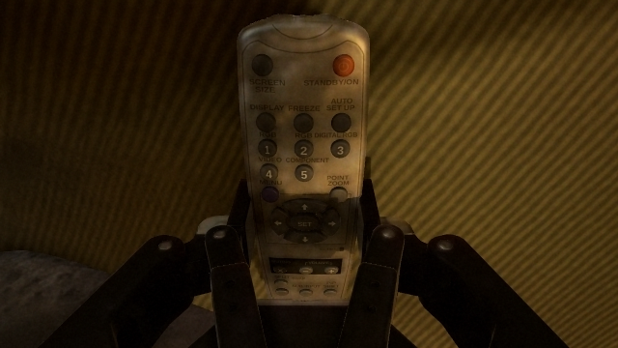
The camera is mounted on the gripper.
depth of the silver remote control @ (305, 197): 168 mm
closer to camera (the spot at (312, 88) vs the spot at (491, 187)): the spot at (312, 88)
the spot at (29, 236) camera range: 260 mm
the spot at (229, 297) camera range: 114 mm
estimated depth of the spot at (354, 216): 173 mm
